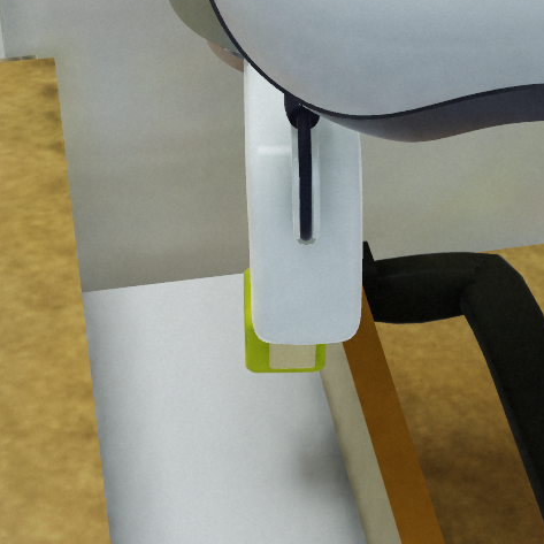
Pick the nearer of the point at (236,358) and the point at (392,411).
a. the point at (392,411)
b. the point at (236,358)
a

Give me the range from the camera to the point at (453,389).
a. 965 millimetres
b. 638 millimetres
a

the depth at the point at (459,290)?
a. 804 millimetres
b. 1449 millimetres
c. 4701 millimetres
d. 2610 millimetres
a

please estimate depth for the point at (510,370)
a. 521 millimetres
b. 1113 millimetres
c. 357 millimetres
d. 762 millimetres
d

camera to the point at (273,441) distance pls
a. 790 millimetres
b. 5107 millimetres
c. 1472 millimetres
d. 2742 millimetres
a

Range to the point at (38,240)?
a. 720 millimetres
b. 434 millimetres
a

